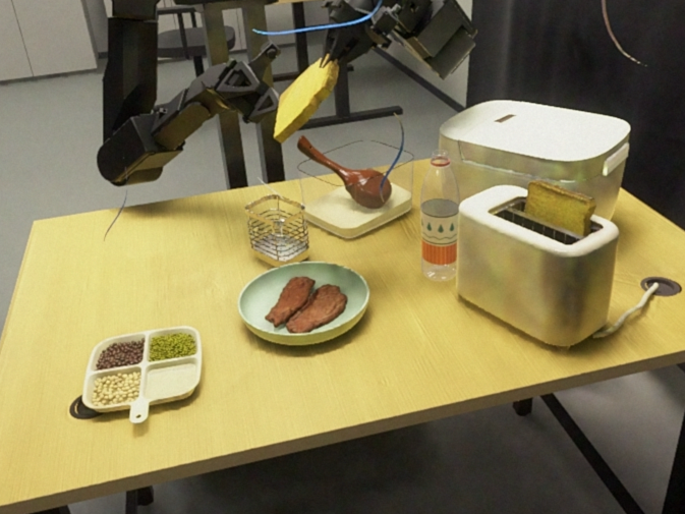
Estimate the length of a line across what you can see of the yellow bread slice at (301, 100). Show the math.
Physical size ≈ 13.3 cm
Edges: (274, 127), (337, 65)
Size in the image = √((337 - 274)² + (127 - 65)²) = 88 px
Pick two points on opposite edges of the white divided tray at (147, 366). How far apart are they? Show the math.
Physical size ≈ 15.9 cm
Edges: (84, 385), (200, 368)
Size in the image = √((200 - 84)² + (385 - 368)²) = 117 px
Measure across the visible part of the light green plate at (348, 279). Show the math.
Physical size ≈ 20.4 cm
Edges: (238, 303), (367, 303)
Size in the image = 367 - 238 = 129 px
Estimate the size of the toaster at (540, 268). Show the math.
Physical size ≈ 23.4 cm
Edges: (458, 238), (611, 294)
Size in the image = √((611 - 458)² + (294 - 238)²) = 163 px
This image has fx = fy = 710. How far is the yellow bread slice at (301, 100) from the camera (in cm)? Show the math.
Distance from the camera = focal length × physical size / size in the image = 710 × 13.3 / 88 = 107.3 cm
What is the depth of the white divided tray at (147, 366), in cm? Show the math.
Distance from the camera = focal length × physical size / size in the image = 710 × 15.9 / 117 = 96.5 cm
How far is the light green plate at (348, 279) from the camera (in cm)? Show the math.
Distance from the camera = focal length × physical size / size in the image = 710 × 20.4 / 129 = 112.3 cm
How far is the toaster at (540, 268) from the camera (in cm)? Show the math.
Distance from the camera = focal length × physical size / size in the image = 710 × 23.4 / 163 = 101.9 cm
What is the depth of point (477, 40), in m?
2.769
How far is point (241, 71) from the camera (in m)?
1.203
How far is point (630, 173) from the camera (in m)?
1.889
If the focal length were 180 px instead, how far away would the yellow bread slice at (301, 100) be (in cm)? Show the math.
Distance from the camera = focal length × physical size / size in the image = 180 × 13.3 / 88 = 27.2 cm
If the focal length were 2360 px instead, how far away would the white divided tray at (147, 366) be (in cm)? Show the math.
Distance from the camera = focal length × physical size / size in the image = 2360 × 15.9 / 117 = 320.7 cm
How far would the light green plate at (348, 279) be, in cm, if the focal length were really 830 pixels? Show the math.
Distance from the camera = focal length × physical size / size in the image = 830 × 20.4 / 129 = 131.3 cm
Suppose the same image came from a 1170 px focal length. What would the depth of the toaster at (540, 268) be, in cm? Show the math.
Distance from the camera = focal length × physical size / size in the image = 1170 × 23.4 / 163 = 168.0 cm
